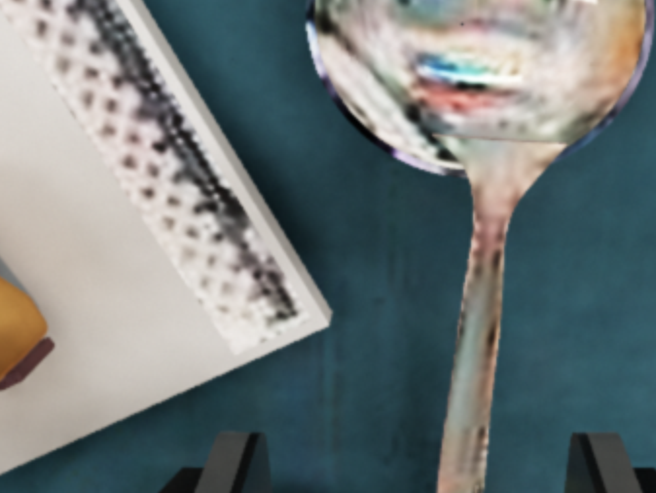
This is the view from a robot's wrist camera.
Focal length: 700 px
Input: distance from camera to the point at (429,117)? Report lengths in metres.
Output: roughly 0.155 m
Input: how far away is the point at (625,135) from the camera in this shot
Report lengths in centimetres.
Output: roughly 17.5 cm
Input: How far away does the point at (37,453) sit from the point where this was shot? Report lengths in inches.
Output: roughly 8.8 in
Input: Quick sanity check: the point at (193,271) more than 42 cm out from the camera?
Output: no
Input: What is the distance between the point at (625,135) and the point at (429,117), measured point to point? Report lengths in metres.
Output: roughly 0.059 m
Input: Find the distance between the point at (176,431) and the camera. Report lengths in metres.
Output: roughly 0.225 m
